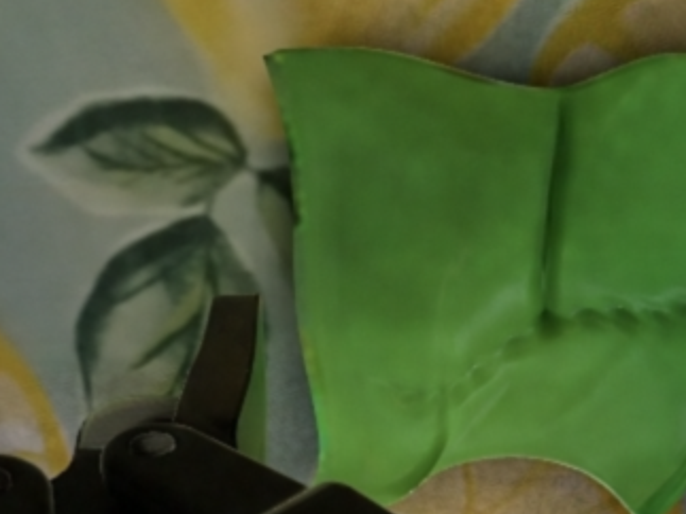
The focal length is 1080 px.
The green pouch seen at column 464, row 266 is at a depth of 18 cm.
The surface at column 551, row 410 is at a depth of 19 cm.
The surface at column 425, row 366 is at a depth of 19 cm.
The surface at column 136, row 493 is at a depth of 11 cm.
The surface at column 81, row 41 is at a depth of 18 cm.
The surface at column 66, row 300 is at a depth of 20 cm.
